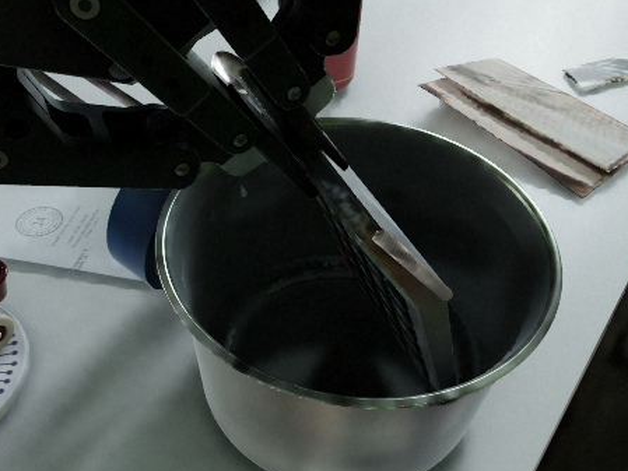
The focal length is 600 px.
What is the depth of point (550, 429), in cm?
32.2
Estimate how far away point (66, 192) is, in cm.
40.8
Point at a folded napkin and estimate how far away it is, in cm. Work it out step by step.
Location: (554, 137)
Edges: (433, 68), (619, 170)
Apparent span = sqrt((619 - 433)^2 + (170 - 68)^2) = 212 px
True span: about 17.6 cm
Depth = focal length * true span / apparent span = 600 * 17.6 / 212 = 49.8 cm
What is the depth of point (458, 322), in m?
0.35
